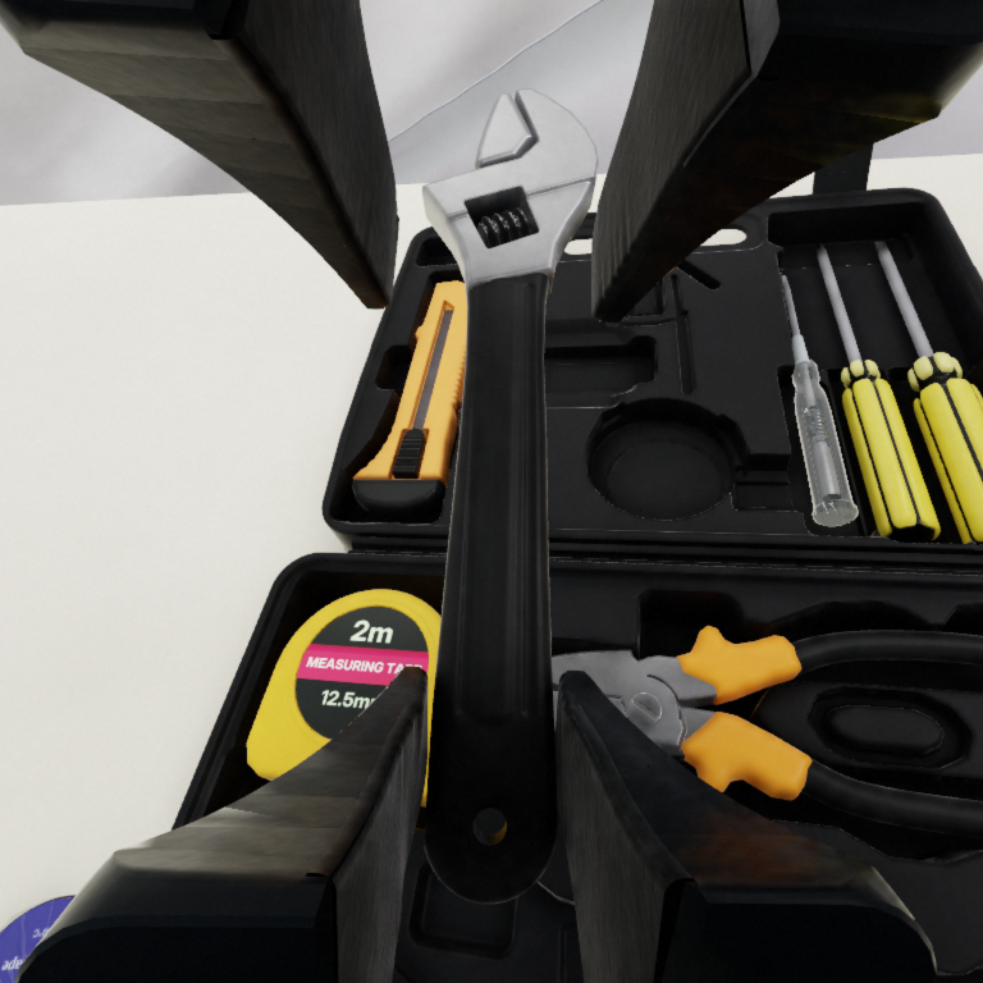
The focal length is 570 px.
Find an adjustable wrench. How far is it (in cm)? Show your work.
Position in the image: (504, 269)
Endpoints: (465, 899), (515, 91)
Span in pixels = √((515 − 465)² + (899 − 91)²) = 810 px
Physical span ≈ 19.0 cm
Distance from the camera = focal length × physical span / span in pixels = 570 × 19.0 / 810 = 13.4 cm
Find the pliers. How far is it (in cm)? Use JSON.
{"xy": [739, 748], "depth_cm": 15.2}
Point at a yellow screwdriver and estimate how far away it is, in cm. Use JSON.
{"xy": [951, 401], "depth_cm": 21.6}
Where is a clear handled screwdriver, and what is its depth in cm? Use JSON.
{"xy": [823, 431], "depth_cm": 21.4}
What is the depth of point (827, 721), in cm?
16.1
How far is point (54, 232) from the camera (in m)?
0.495
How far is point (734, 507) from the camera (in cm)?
21.3
